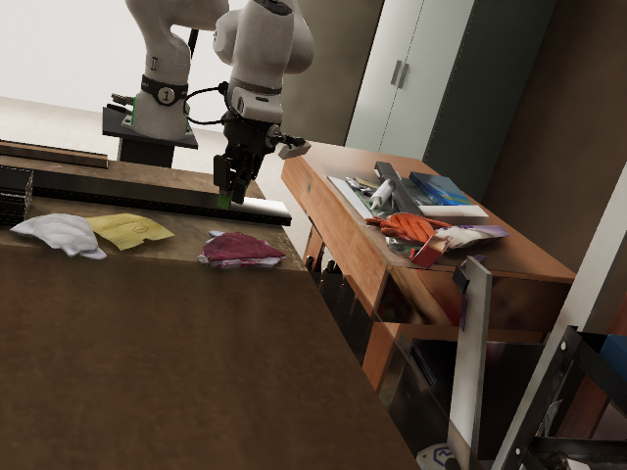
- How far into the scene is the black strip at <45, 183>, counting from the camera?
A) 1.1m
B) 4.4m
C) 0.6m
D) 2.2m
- A)
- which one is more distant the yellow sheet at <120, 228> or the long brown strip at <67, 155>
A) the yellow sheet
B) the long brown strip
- B)
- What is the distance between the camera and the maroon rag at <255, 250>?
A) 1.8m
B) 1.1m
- B)
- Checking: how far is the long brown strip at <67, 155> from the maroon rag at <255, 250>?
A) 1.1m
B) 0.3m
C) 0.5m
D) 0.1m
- C)
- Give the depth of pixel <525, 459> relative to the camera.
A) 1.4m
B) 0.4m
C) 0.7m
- A)
